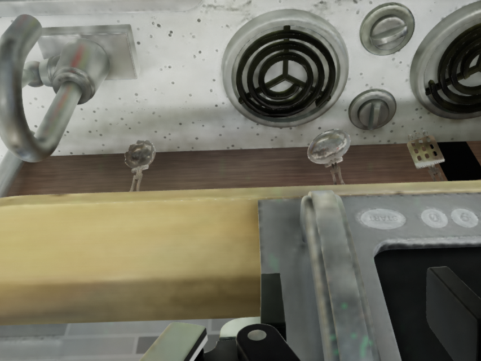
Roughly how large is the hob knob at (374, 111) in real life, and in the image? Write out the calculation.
True size ≈ 3.6 cm
Endpoints: (360, 123), (386, 102)
Apparent size = √((386 − 360)² + (123 − 102)²) = 33 px
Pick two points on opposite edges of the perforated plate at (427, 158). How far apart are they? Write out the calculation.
True size ≈ 2.7 cm
Endpoints: (415, 164), (442, 153)
Apparent size = √((442 − 415)² + (164 − 153)²) = 29 px
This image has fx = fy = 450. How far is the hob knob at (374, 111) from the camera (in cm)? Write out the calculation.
Depth = focal length × true size ÷ apparent size = 450 × 3.6 ÷ 33 = 49.1 cm
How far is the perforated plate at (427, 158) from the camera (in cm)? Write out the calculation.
Depth = focal length × true size ÷ apparent size = 450 × 2.7 ÷ 29 = 41.9 cm
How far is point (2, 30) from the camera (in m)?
0.449
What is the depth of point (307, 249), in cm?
23.7
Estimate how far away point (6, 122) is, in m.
0.289
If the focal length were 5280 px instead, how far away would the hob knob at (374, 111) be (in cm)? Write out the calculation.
Depth = focal length × true size ÷ apparent size = 5280 × 3.6 ÷ 33 = 576.0 cm
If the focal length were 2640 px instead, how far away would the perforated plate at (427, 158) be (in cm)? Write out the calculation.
Depth = focal length × true size ÷ apparent size = 2640 × 2.7 ÷ 29 = 245.8 cm
